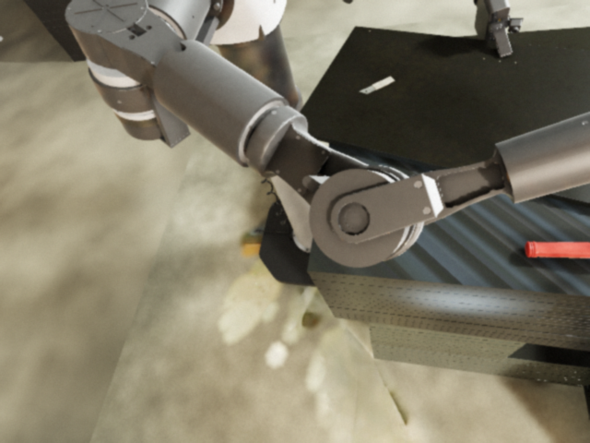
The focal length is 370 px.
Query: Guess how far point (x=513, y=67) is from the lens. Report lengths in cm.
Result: Roughly 81 centimeters
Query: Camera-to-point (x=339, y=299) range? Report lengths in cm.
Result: Roughly 80 centimeters
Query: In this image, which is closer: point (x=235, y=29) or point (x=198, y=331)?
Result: Point (x=235, y=29)
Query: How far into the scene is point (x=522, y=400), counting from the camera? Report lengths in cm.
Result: Roughly 127 centimeters
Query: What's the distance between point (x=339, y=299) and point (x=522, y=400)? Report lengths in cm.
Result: Roughly 94 centimeters
